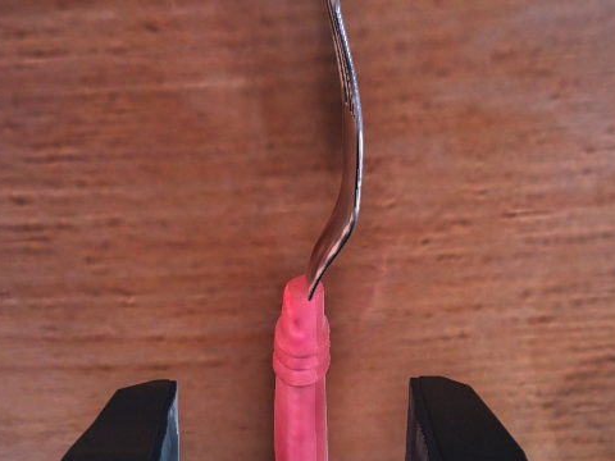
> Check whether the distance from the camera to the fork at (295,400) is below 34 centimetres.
Yes.
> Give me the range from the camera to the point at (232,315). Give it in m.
About 0.201 metres.
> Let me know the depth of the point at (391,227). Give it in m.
About 0.194 metres.
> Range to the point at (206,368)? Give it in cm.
About 20.6 centimetres.
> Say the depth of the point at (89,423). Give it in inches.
About 8.3 inches.
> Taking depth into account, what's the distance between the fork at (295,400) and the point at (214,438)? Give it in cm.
About 3.8 centimetres.
